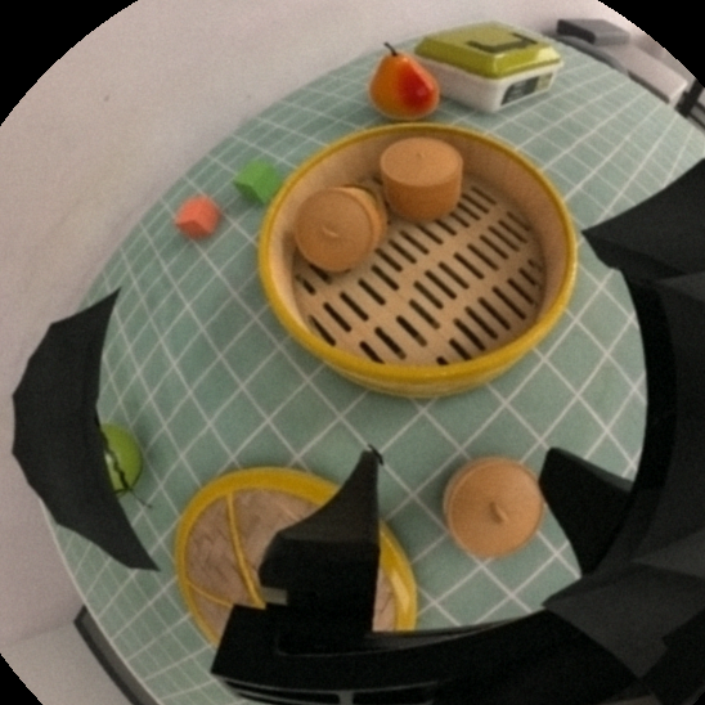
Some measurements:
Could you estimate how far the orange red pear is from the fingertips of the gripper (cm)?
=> Around 35.6 cm, I'd say.
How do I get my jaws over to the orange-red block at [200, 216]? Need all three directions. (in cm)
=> That's 22.2 cm to the left, 15.8 cm up and 19.8 cm forward.
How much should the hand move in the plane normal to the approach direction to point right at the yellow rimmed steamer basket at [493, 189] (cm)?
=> The alignment correction needed for the yellow rimmed steamer basket at [493, 189] in the end effector's frame is 6.5 cm to the right and 16.5 cm up.
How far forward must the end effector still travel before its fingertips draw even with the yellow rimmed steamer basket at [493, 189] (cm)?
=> Still 15.7 cm.
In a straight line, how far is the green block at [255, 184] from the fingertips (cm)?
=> About 31.1 cm straight-line.
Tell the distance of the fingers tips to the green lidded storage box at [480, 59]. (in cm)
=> Around 40.0 cm to the green lidded storage box.
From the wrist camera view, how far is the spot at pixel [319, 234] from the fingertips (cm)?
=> 17.6 cm from the fingertips.
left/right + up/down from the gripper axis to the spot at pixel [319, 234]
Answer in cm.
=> To center the spot at pixel [319, 234] on the tool axis, the gripper moves 7.8 cm to the left and 10.9 cm up.
